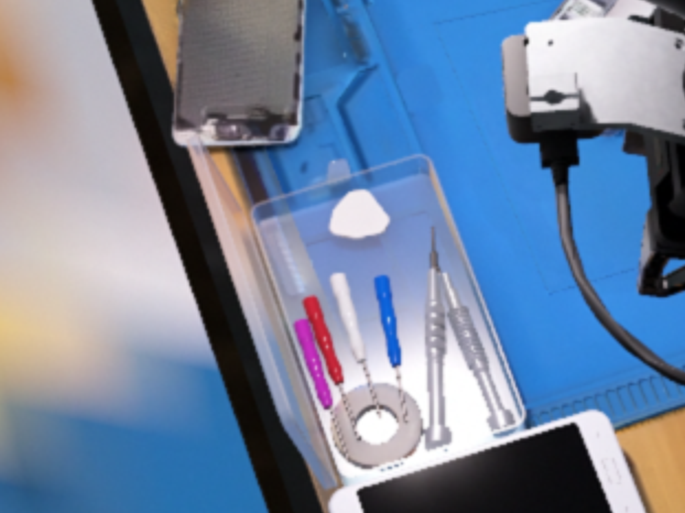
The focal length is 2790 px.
9.9 feet: is the silver screwdriver at <437, 377> farther than that from the camera?
1. No 2. Yes
-> 1. No
Tell me how far into the scene the white triangular pick at <353, 210> sits, measured from the camera.
1. 8.0 feet 2. 5.0 feet 3. 20.1 feet 4. 12.6 feet
-> 2. 5.0 feet
If you stretched a string from the silver screwdriver at <437, 377> straight to the red screwdriver at <335, 373>, how long would it be?
1. 0.3 feet 2. 0.2 feet
-> 2. 0.2 feet
The grey ring at <412, 428> is how far from the camera?
1. 9.4 feet 2. 4.8 feet
-> 2. 4.8 feet
